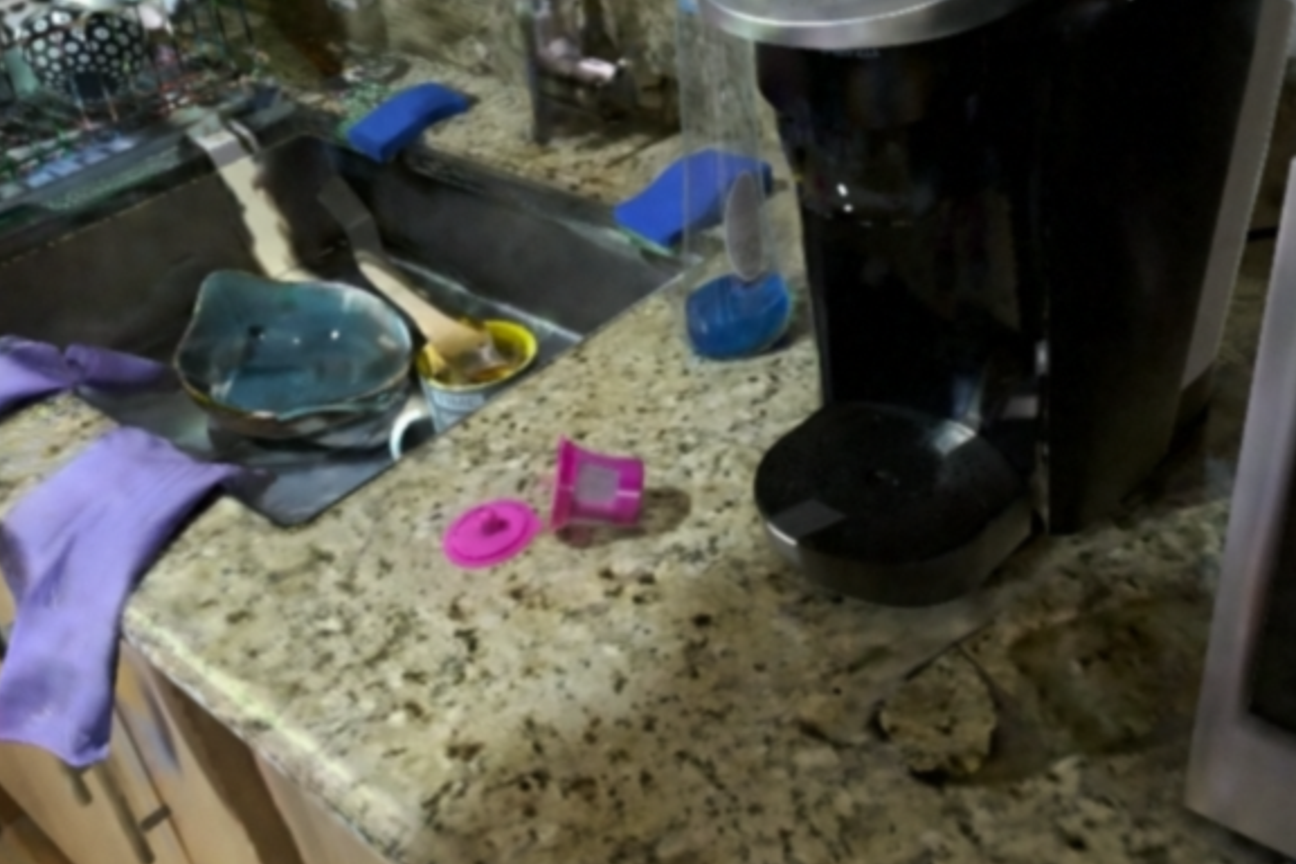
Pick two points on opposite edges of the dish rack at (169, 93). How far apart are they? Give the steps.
Actual span ≈ 13.2 cm
Edges: (76, 19), (131, 166)
Span in pixels = √((131 - 76)² + (166 - 19)²) = 157 px
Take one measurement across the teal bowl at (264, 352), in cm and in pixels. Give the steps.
Actual span ≈ 18.6 cm
Edges: (178, 344), (406, 374)
Span in pixels = √((406 - 178)² + (374 - 344)²) = 230 px
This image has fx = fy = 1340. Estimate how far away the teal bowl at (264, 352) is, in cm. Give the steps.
Distance = focal length × actual span / span in pixels = 1340 × 18.6 / 230 = 108.4 cm
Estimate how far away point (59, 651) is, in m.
0.69
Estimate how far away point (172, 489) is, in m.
0.74
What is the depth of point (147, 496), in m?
0.74
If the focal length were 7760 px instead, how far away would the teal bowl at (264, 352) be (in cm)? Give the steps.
Distance = focal length × actual span / span in pixels = 7760 × 18.6 / 230 = 627.5 cm
